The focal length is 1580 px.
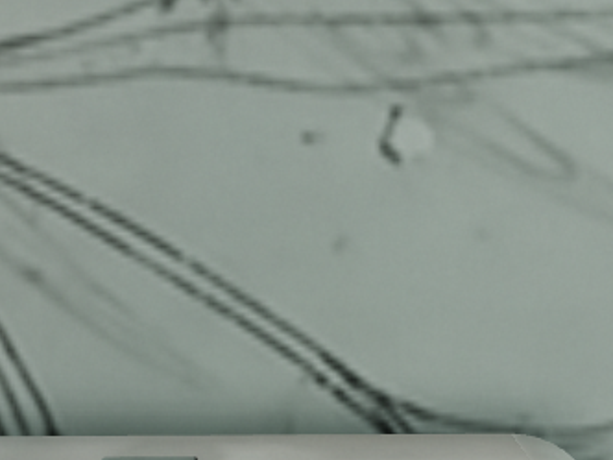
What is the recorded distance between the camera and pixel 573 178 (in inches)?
5.51

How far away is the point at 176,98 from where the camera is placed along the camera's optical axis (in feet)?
0.45

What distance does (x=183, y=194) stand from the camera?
138mm

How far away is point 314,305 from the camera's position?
0.14 meters

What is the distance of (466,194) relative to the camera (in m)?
0.14

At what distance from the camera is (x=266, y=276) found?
139 millimetres

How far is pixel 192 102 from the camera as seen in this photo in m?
0.14

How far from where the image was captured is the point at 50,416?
140 millimetres

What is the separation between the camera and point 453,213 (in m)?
0.14

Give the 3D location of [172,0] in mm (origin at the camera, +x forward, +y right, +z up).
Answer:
(135, -12, 20)
